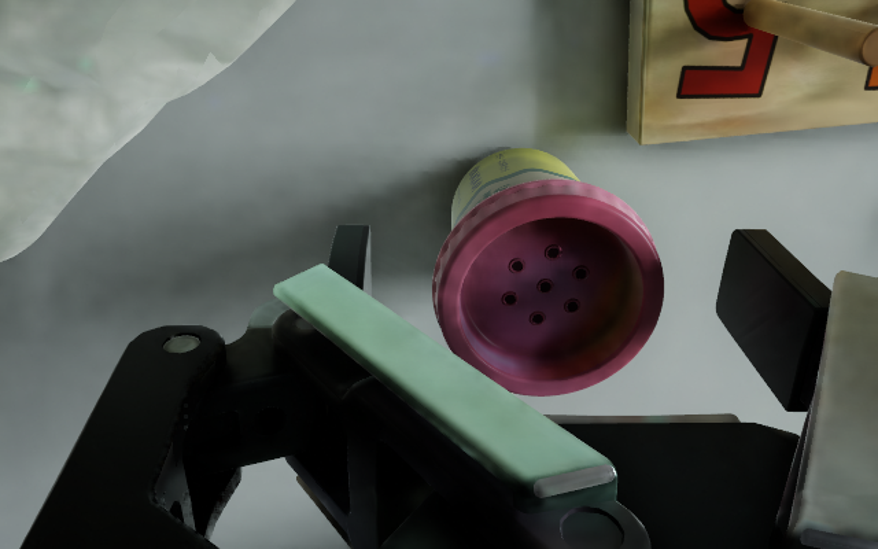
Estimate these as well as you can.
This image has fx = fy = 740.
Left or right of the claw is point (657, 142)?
right
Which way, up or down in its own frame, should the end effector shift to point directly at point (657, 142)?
up
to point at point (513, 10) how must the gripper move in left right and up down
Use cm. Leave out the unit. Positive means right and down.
[-0.3, -4.6]
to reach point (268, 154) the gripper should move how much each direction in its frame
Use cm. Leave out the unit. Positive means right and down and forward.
[-6.8, -0.9, 4.0]
